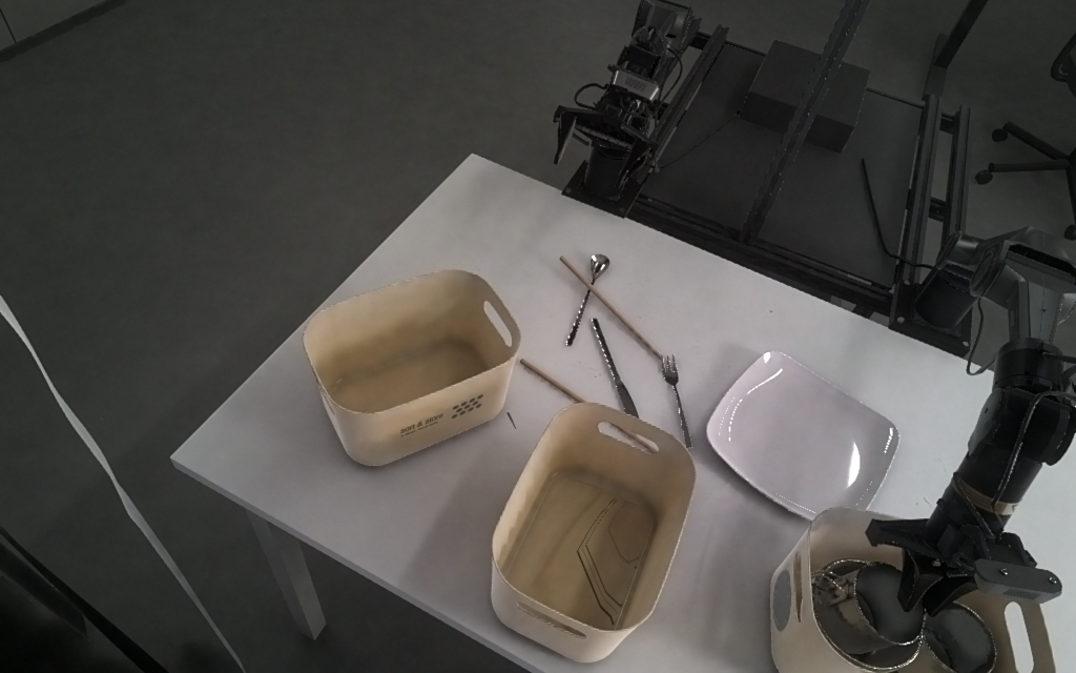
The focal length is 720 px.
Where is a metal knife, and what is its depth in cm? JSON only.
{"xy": [628, 410], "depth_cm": 101.8}
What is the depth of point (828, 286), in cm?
130.7
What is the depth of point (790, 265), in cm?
130.4
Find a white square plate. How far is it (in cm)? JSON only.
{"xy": [839, 464], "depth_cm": 100.1}
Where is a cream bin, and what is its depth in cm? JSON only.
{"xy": [433, 339], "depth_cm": 103.8}
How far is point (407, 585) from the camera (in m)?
0.832
